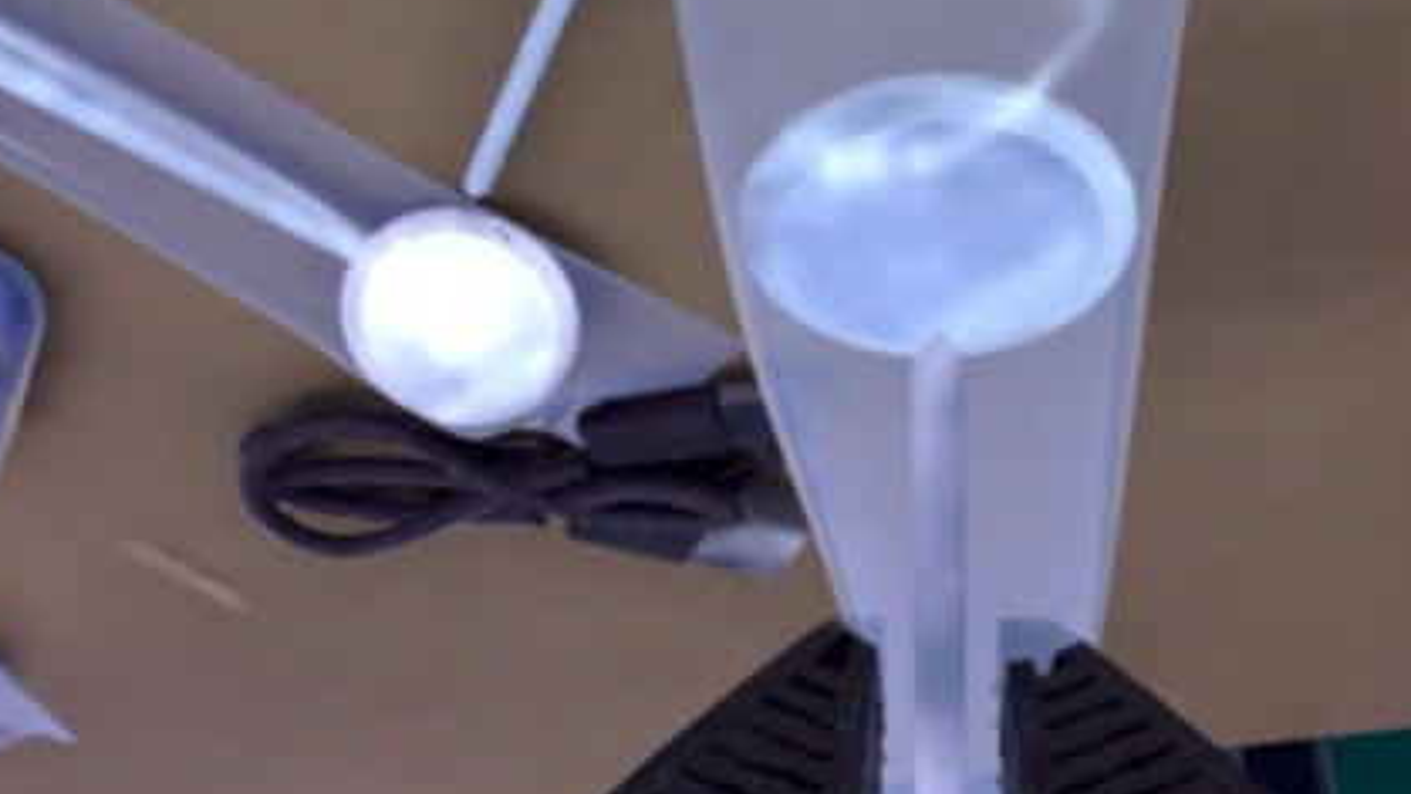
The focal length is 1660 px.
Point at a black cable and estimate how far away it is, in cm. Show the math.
Location: (639, 437)
Endpoints: (239, 481), (769, 481)
Size in the image = 769 - 239 = 530 px
True size ≈ 5.7 cm
Depth = focal length * true size / size in the image = 1660 * 5.7 / 530 = 17.9 cm
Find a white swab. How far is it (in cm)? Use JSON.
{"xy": [558, 5], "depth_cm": 13.4}
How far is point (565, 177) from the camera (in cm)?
15.5
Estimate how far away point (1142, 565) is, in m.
0.208
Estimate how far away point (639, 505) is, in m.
0.184
